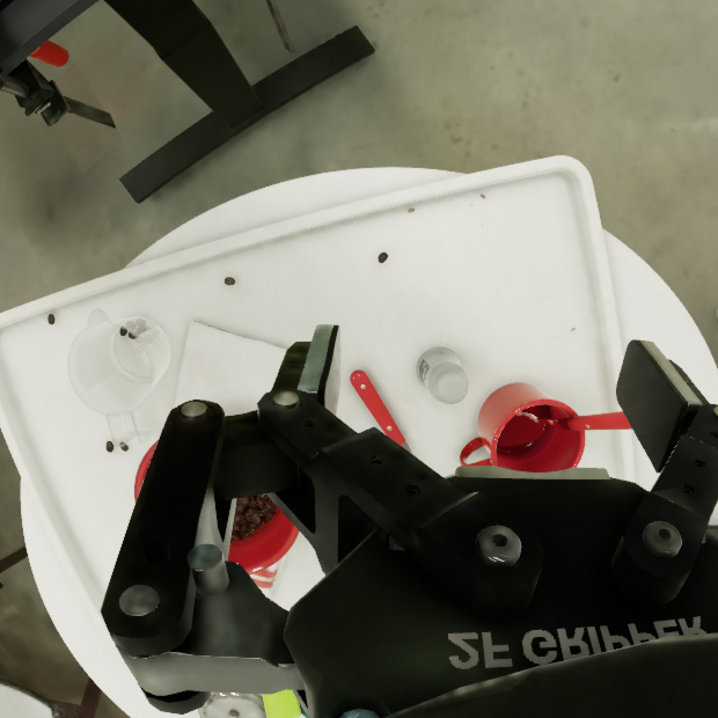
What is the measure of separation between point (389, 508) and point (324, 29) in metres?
1.280

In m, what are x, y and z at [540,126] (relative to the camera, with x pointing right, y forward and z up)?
(0.415, 1.174, 0.537)

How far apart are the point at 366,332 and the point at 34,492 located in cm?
40.1

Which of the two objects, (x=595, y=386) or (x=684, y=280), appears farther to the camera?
(x=684, y=280)

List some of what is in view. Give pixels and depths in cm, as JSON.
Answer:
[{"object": "small shaker", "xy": [434, 363], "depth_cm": 50.0}, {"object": "clear container", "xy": [105, 381], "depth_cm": 49.8}]

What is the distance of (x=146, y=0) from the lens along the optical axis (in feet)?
1.547

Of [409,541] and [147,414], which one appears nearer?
[409,541]

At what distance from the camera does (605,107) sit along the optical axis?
3.816ft

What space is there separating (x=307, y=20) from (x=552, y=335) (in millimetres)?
981

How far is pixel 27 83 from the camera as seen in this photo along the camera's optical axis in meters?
0.347

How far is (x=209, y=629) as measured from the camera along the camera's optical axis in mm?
74

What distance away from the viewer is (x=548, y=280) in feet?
1.720

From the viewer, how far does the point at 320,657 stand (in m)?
0.066

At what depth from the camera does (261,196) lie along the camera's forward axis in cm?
50.3

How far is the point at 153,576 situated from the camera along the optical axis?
0.075 meters

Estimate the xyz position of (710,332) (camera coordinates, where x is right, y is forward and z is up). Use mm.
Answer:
(943, 1303, 68)

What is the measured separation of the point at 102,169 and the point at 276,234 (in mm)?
917

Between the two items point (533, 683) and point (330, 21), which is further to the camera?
point (330, 21)
